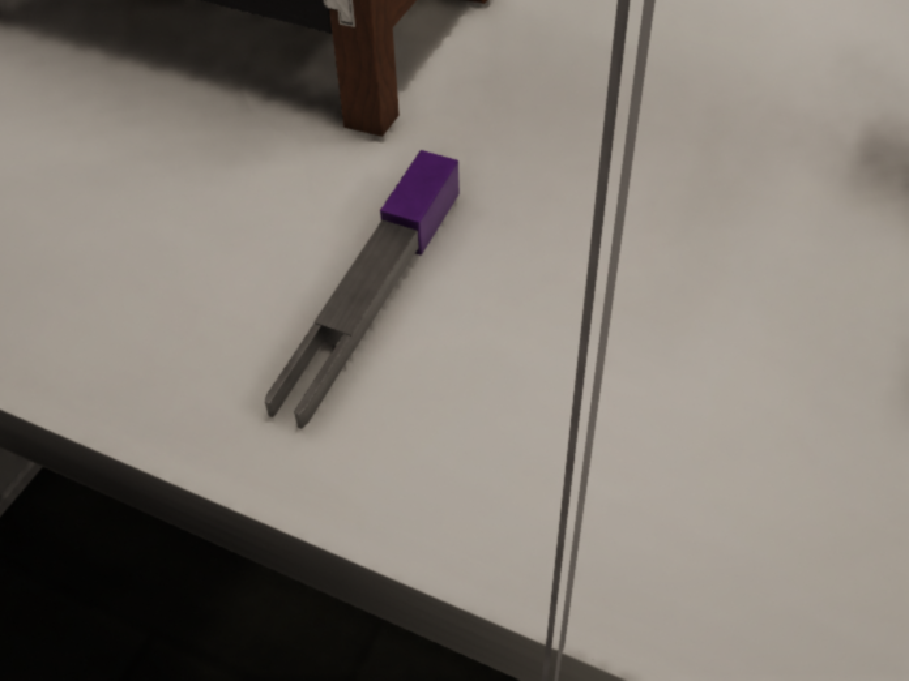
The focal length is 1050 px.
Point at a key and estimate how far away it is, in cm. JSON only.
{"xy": [436, 187], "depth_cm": 33.3}
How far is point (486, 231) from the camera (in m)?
0.344
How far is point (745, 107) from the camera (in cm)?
38.4
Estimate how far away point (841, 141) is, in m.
0.370
